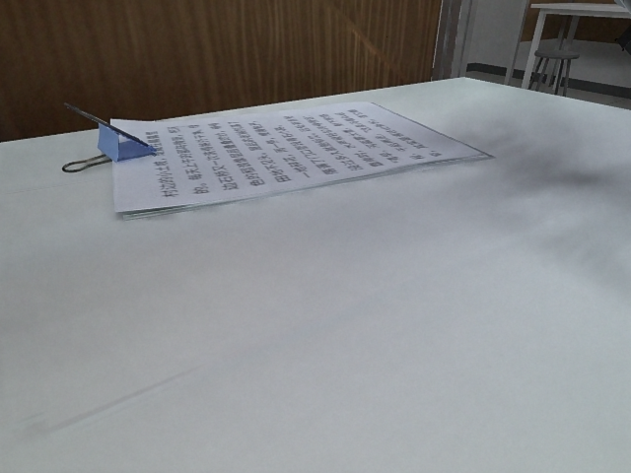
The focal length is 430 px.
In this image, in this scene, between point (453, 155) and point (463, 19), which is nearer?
point (453, 155)

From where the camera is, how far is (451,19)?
689 millimetres

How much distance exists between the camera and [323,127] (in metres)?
0.437

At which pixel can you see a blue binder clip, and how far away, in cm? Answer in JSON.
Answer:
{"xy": [111, 139], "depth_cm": 34.3}

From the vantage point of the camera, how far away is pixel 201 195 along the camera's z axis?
29.3 cm

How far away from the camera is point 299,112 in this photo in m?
0.486

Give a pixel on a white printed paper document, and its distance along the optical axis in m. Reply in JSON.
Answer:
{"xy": [169, 185], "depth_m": 0.303}

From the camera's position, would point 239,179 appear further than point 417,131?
No

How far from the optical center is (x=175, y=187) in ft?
0.988

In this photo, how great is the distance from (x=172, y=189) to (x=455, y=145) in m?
0.253

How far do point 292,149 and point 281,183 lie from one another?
0.076 metres

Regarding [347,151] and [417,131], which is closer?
[347,151]

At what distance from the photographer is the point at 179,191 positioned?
0.296m

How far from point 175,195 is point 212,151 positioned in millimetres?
92

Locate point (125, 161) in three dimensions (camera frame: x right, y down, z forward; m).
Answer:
(-0.152, -0.060, 0.340)

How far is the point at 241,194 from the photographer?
297mm

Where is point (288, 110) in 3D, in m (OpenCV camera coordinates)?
(-0.032, -0.146, 0.494)

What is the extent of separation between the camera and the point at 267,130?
1.397ft

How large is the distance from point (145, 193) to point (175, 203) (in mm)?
26
